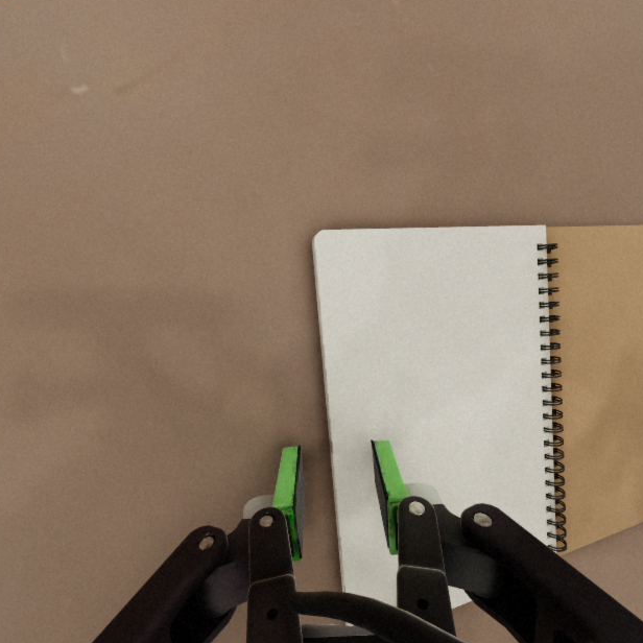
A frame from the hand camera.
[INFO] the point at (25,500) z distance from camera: 12.4 cm
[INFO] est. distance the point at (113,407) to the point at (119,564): 6.8 cm
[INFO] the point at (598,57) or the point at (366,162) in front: the point at (366,162)
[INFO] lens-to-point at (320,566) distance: 16.0 cm
